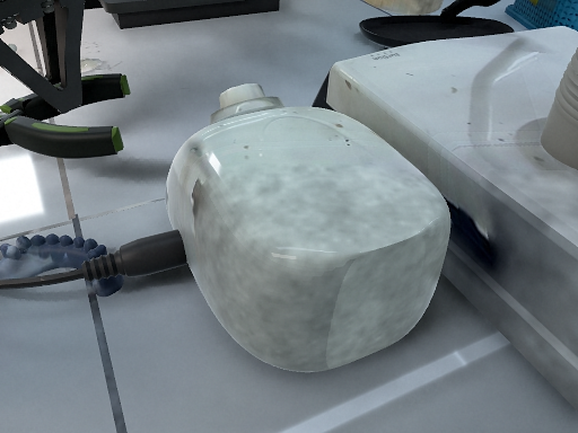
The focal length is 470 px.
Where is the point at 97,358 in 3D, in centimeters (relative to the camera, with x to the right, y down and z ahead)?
(-7.8, 5.8, 19.5)

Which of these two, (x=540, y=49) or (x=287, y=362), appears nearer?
(x=287, y=362)

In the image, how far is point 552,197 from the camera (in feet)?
0.60

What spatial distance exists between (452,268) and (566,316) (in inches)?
2.20

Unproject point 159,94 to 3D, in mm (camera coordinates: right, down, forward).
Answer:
(-103, -98, 379)

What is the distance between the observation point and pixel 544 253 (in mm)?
176

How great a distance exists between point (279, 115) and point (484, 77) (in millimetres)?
124

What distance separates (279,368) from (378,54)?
18.7 cm

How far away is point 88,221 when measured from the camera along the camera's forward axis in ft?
0.85

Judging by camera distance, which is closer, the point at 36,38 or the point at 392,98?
the point at 392,98

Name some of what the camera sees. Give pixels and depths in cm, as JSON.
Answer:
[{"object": "black cable plug", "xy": [132, 254], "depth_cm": 20.7}, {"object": "off-white rounded container", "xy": [350, 242], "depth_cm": 15.7}]

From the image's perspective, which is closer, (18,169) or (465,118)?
(465,118)

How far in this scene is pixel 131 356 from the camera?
0.20 metres

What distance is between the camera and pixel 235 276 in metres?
0.17

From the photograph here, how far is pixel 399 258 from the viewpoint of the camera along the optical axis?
0.17 m

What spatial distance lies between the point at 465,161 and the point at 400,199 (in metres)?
0.05

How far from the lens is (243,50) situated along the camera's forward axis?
0.46 m

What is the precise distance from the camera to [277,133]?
0.681ft
